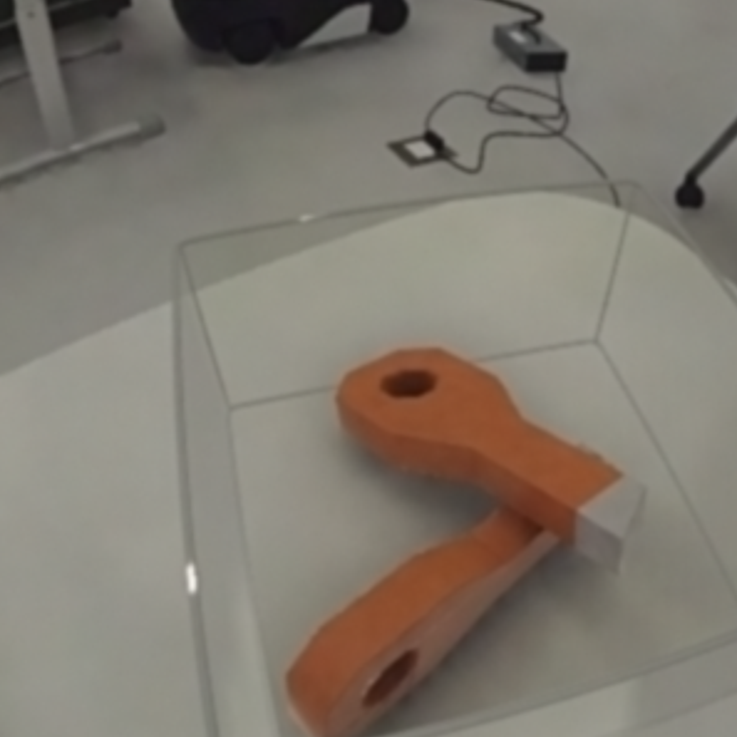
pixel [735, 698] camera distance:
4 inches.
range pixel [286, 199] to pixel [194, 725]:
55 inches.
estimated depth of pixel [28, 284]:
51 inches.
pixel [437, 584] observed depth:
4 inches.
